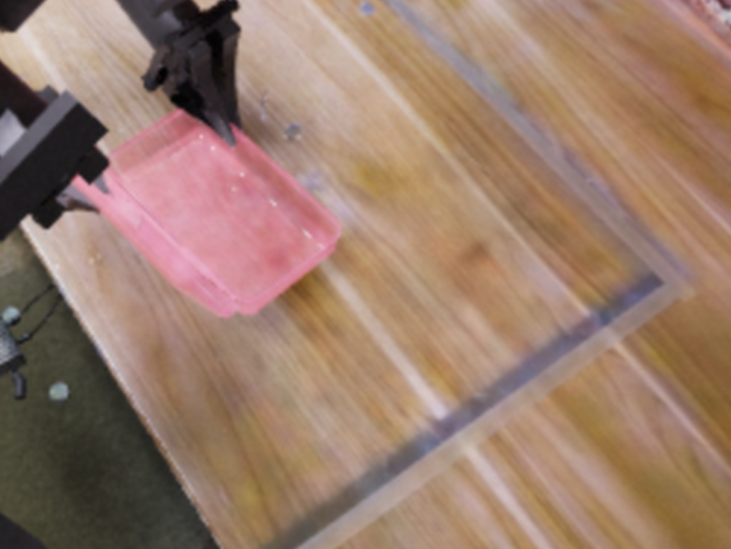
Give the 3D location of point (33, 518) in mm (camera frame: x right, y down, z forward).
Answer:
(-605, 445, 1495)

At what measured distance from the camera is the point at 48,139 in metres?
0.463

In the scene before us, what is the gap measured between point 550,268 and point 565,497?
0.216 m

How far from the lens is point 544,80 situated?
36.87 inches

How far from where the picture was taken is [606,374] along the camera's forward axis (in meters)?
0.791

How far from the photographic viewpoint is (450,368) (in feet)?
2.550

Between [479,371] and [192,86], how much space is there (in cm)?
37.2

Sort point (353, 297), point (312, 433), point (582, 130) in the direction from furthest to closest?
1. point (582, 130)
2. point (353, 297)
3. point (312, 433)

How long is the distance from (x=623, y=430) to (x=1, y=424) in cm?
122.3

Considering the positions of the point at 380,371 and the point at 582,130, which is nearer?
the point at 380,371

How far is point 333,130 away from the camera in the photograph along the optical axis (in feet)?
2.893

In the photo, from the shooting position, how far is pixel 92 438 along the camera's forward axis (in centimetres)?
157.3

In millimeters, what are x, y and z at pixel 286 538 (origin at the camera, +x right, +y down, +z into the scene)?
(-65, 217, 693)

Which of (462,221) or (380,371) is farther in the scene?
(462,221)

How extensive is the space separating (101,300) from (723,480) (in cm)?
56.3

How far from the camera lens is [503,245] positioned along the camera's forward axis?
0.841 m

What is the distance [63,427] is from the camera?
1576mm
